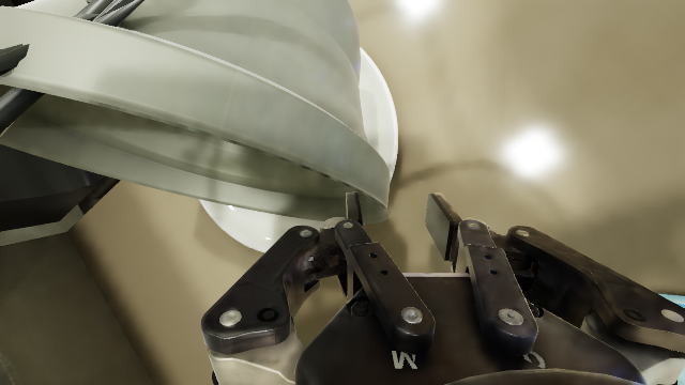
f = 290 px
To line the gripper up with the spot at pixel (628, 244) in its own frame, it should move 18.1 centimetres right and 4.3 centimetres down.
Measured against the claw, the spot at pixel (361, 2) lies left.
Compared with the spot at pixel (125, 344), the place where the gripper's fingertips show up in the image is higher.
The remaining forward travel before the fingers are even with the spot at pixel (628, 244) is 2.2 centimetres.
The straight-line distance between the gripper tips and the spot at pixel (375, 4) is 17.9 centimetres.
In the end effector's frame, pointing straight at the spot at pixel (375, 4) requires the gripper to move up.
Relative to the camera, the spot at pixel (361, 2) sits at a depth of 24.5 centimetres.
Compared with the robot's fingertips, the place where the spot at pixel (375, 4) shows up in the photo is higher.
